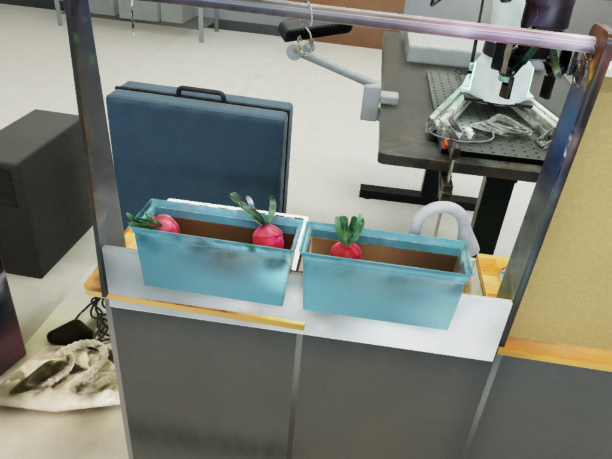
I'd like the distance from the camera to the light blue planter near x=406, y=265.
0.92 meters.
The grey faucet near x=428, y=211 closer than 2 meters to the lens? (yes/no)
Yes.
Guess how far the red radish near x=273, y=233 is from the lens.
0.88 meters.
